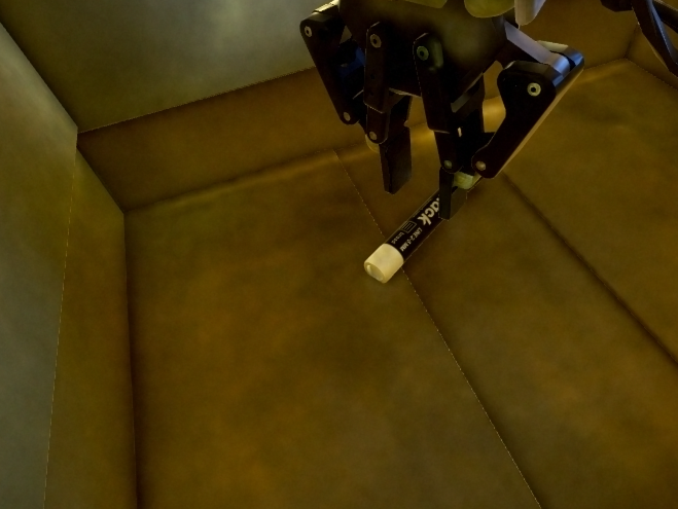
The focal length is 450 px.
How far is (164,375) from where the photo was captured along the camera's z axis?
259 mm

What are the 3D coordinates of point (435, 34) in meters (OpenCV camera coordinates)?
(0.039, -0.089, 0.182)

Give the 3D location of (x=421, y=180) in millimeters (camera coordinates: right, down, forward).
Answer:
(63, -56, 340)

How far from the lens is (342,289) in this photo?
0.922 ft

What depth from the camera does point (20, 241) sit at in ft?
0.605

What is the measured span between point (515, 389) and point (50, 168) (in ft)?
0.866

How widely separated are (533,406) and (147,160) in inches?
11.69

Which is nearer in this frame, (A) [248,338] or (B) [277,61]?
(A) [248,338]

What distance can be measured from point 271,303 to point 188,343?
0.175 ft

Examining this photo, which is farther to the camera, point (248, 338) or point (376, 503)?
point (248, 338)

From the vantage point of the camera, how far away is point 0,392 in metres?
0.144

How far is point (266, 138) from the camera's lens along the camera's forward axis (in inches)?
13.68

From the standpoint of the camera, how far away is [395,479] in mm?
208

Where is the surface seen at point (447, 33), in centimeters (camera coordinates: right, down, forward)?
(4.3, -8.8, 17.8)

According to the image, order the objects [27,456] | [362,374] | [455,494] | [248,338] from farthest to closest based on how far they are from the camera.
[248,338] → [362,374] → [455,494] → [27,456]

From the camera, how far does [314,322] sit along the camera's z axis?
0.268 meters

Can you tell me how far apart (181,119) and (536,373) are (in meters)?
0.277

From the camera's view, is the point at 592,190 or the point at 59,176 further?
the point at 592,190

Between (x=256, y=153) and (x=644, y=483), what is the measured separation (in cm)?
31.4

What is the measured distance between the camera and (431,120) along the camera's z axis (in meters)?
0.205

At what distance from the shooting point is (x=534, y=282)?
10.68 inches

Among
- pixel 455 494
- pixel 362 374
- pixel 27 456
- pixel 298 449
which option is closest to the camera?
pixel 27 456

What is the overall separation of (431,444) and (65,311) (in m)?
0.186
